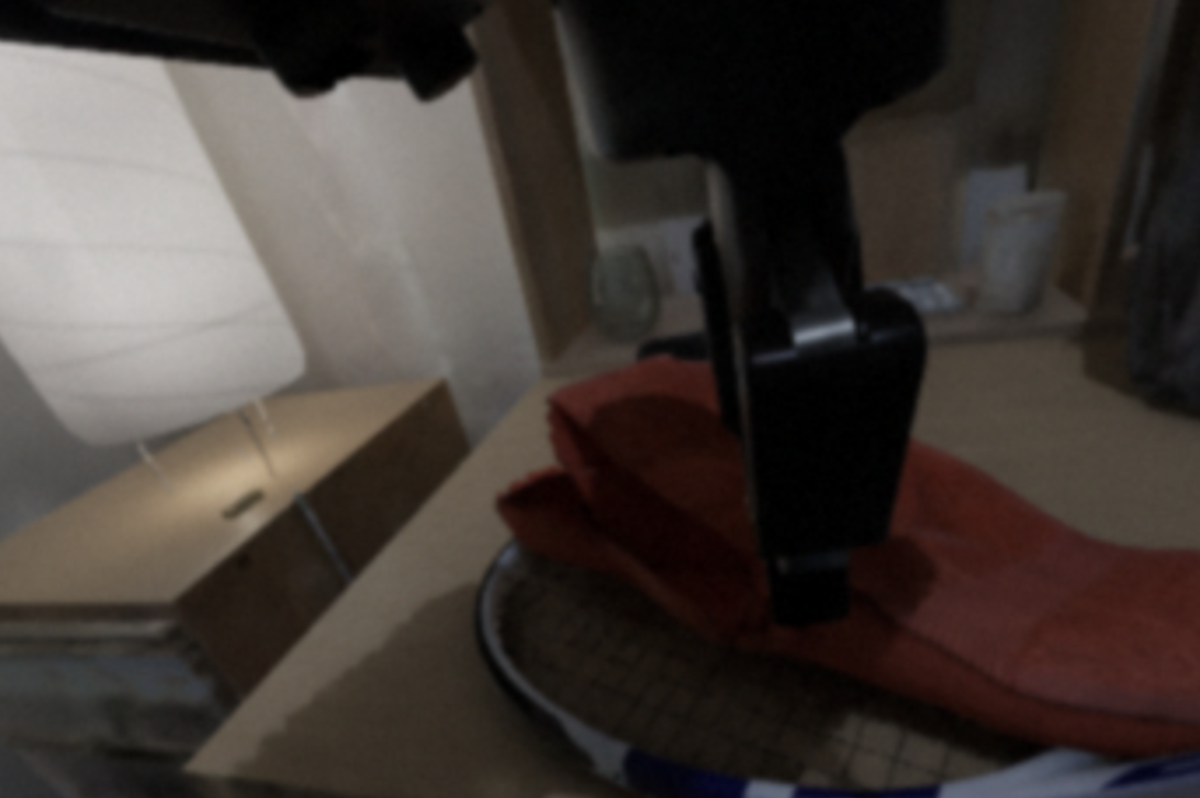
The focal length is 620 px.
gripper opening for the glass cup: 8.6 centimetres
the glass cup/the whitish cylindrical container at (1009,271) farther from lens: the glass cup
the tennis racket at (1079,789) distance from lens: 21.7 centimetres
